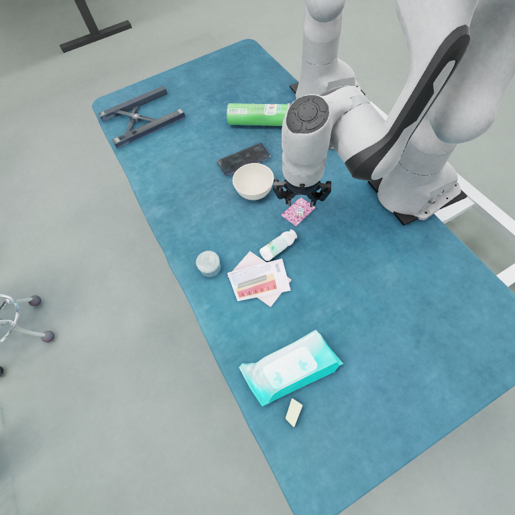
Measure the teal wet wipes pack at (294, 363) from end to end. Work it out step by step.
Real size ≈ 18.8 cm
Edge pixels: (249, 386), (329, 347)
Size in pixels = √((329 - 249)² + (386 - 347)²) = 89 px
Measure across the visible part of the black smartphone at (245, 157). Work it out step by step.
Real size ≈ 15.8 cm
Edge pixels: (220, 168), (266, 150)
Size in pixels = √((266 - 220)² + (168 - 150)²) = 49 px
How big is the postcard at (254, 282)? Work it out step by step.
Real size ≈ 14.0 cm
Edge pixels: (232, 288), (286, 274)
Size in pixels = √((286 - 232)² + (288 - 274)²) = 56 px
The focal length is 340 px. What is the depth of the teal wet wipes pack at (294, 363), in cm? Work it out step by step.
Distance = focal length × real size / size in pixels = 340 × 18.8 / 89 = 71.8 cm
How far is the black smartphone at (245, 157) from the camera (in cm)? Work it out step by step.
Distance = focal length × real size / size in pixels = 340 × 15.8 / 49 = 109.6 cm
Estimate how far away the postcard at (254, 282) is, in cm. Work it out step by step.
Distance = focal length × real size / size in pixels = 340 × 14.0 / 56 = 85.0 cm
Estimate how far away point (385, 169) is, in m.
0.582
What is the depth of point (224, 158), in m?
1.053
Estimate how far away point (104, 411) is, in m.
1.414
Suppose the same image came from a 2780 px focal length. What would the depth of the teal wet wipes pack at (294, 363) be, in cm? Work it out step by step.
Distance = focal length × real size / size in pixels = 2780 × 18.8 / 89 = 587.2 cm
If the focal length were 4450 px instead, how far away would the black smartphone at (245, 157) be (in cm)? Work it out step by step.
Distance = focal length × real size / size in pixels = 4450 × 15.8 / 49 = 1434.9 cm
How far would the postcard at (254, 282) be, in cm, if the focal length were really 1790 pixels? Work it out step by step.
Distance = focal length × real size / size in pixels = 1790 × 14.0 / 56 = 447.5 cm
